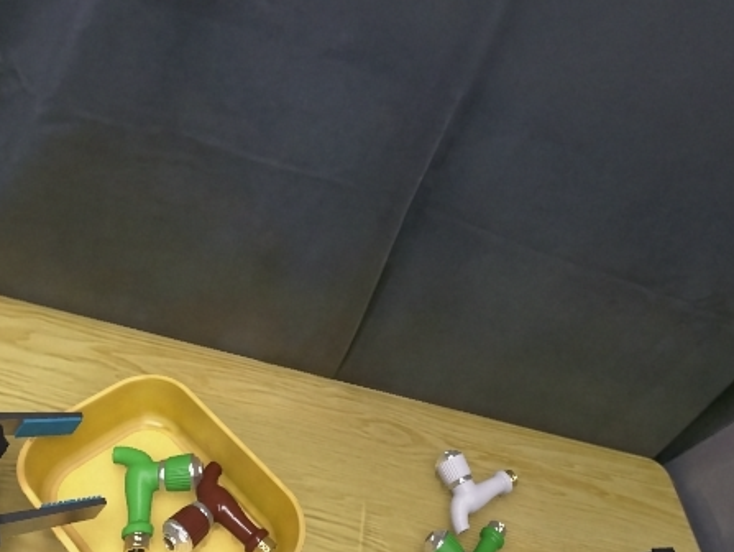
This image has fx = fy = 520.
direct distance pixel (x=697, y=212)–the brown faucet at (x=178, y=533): 552 millimeters
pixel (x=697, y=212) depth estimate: 488 millimeters
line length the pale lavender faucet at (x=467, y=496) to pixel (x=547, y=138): 381 millimeters
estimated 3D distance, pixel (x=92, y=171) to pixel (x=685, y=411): 743 millimeters
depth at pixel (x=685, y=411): 671 millimeters
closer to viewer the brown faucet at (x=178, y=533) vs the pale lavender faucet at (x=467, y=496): the brown faucet
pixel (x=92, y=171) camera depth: 475 millimeters
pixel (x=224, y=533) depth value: 487 millimeters
